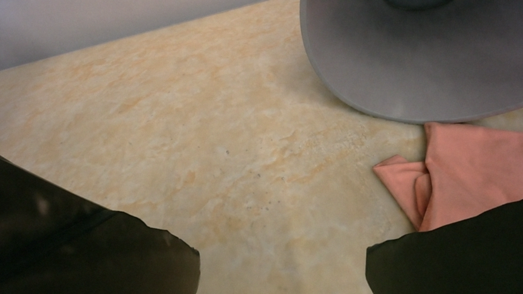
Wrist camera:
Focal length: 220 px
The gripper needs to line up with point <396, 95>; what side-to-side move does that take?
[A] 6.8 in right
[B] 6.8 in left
[A]
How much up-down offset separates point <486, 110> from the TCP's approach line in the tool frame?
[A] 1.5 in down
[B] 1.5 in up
[B]
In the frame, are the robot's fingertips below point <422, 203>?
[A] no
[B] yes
[B]
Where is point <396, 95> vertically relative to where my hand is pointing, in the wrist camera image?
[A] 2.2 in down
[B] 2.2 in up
[B]
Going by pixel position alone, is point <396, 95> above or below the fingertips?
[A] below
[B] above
[B]
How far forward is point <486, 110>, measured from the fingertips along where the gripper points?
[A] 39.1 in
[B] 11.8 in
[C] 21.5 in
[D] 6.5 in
[D]
